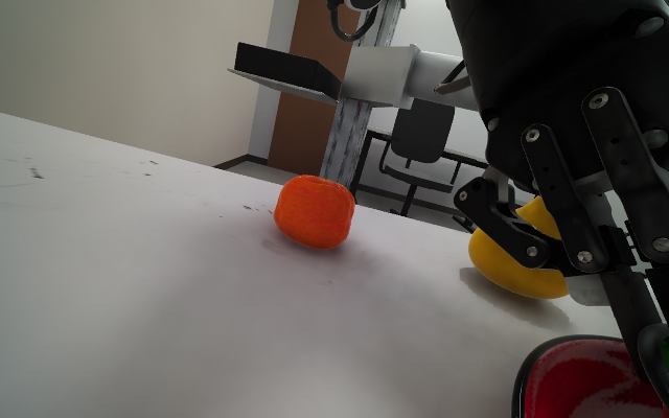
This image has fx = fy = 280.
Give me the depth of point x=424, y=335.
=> 14.3 centimetres.
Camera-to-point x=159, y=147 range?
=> 150.5 centimetres.
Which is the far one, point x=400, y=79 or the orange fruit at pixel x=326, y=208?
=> Point x=400, y=79.
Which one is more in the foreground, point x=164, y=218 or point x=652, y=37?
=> Point x=652, y=37.
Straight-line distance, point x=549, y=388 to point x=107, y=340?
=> 15.5 centimetres.
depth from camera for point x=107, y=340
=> 9.5 centimetres.
